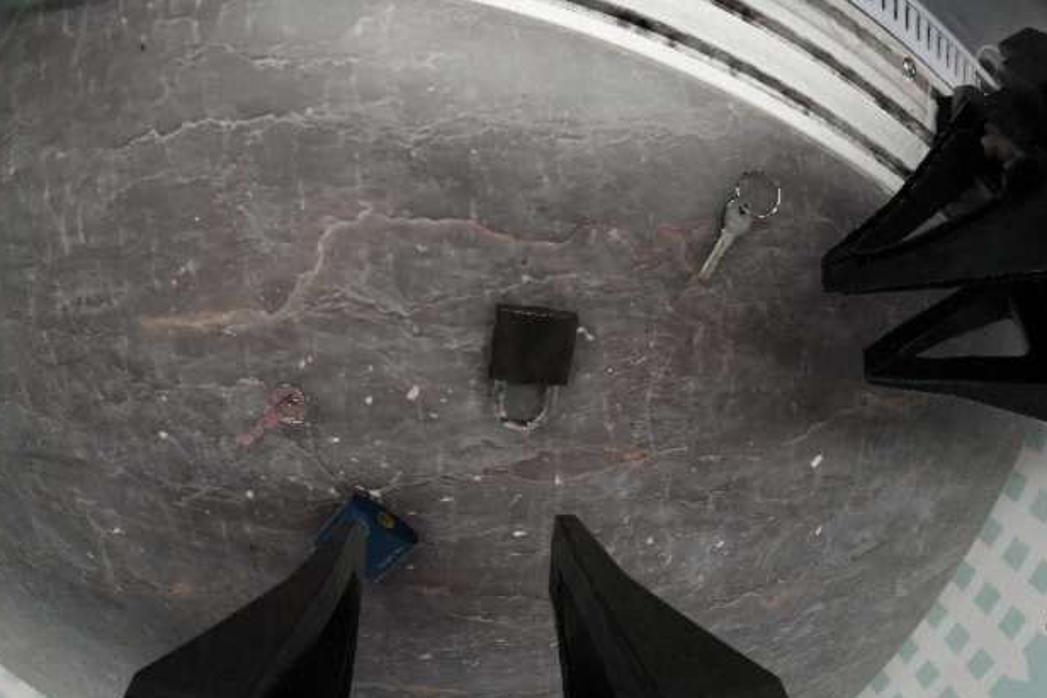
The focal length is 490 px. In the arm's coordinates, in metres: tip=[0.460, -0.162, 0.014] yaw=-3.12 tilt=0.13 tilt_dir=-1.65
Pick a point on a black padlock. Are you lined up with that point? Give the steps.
Black padlock: pixel (520, 359)
Where the gripper would land: (457, 408)
Error right in the image ≈ 0.025 m
Error up in the image ≈ 0.026 m
Image right, in the arm's axes = (cos(yaw), sin(yaw)) = (cos(-3.12), sin(-3.12)) = (-1.000, -0.022)
Image up, in the arm's axes = (-sin(yaw), cos(yaw)) = (0.022, -1.000)
Move = error right × image right + error up × image up = 0.025 × (-1.000, -0.022) + 0.026 × (0.022, -1.000) = (-0.024, -0.027) m
New position = tip + move = (0.460, -0.162) + (-0.024, -0.027) = (0.436, -0.189) m
Distance to move = √((-0.024)² + (-0.027)²) = 0.036 m
Lined up (within 0.02 m)? 0.036 ≥ 0.02, so no
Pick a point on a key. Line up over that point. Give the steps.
Key: pixel (279, 398)
Where the gripper would land: (457, 408)
Error right in the image ≈ -0.076 m
Error up in the image ≈ 0.005 m
Image right, in the arm's axes = (cos(yaw), sin(yaw)) = (cos(-3.12), sin(-3.12)) = (-1.000, -0.022)
Image up, in the arm's axes = (-sin(yaw), cos(yaw)) = (0.022, -1.000)
Move = error right × image right + error up × image up = -0.076 × (-1.000, -0.022) + 0.005 × (0.022, -1.000) = (0.076, -0.003) m
New position = tip + move = (0.460, -0.162) + (0.076, -0.003) = (0.536, -0.165) m
Distance to move = √(0.076² + (-0.003)²) = 0.076 m
Lined up before the move (within 0.02 m)? 0.076 ≥ 0.02, so no
